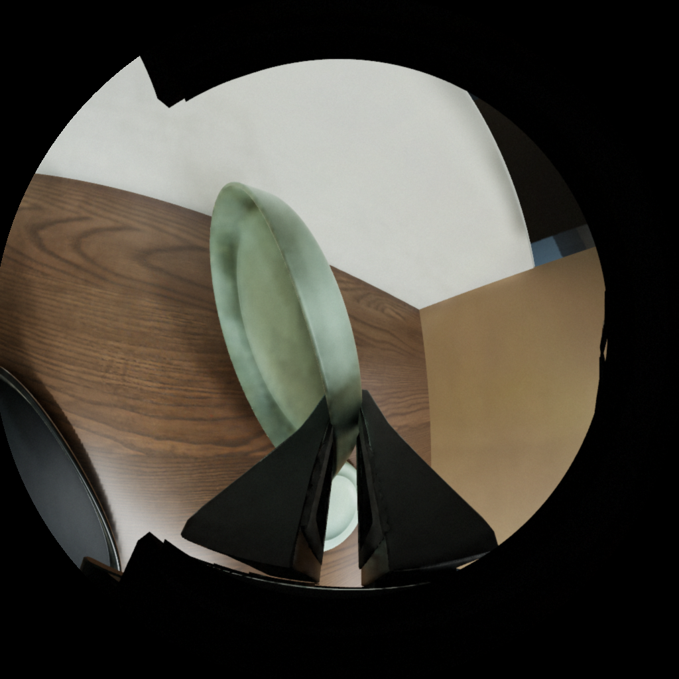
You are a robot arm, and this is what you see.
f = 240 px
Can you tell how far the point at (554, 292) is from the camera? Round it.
0.39 m
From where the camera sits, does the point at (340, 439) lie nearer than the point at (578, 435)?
yes
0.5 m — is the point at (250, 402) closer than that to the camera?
yes
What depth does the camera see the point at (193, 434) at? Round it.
0.24 m
